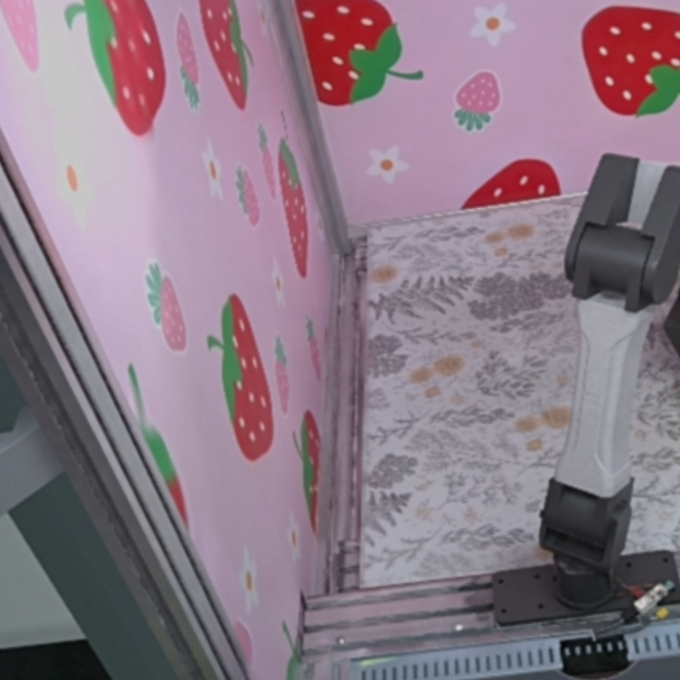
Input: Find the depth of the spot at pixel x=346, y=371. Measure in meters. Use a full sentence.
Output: The camera's distance to the spot at pixel x=346, y=371 comes out to 1.66 meters.
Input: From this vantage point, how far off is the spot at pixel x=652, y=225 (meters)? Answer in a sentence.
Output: Along the camera's viewing axis, the spot at pixel x=652, y=225 is 1.03 meters out.
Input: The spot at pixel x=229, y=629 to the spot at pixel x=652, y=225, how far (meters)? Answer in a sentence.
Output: In the real scene, the spot at pixel x=229, y=629 and the spot at pixel x=652, y=225 are separated by 0.51 meters, point to point.
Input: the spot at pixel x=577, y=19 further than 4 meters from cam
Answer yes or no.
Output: No
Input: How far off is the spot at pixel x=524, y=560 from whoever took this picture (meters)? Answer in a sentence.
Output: Relative to the camera, the spot at pixel x=524, y=560 sits at a depth of 1.28 meters.
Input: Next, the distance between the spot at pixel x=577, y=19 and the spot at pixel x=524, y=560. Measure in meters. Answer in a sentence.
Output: The vector from the spot at pixel x=577, y=19 to the spot at pixel x=524, y=560 has a length of 0.80 meters.
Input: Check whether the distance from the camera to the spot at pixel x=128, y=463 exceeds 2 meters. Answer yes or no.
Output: No
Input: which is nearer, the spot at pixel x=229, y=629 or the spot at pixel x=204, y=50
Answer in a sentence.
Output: Checking the spot at pixel x=229, y=629 against the spot at pixel x=204, y=50, the one with less depth is the spot at pixel x=229, y=629.
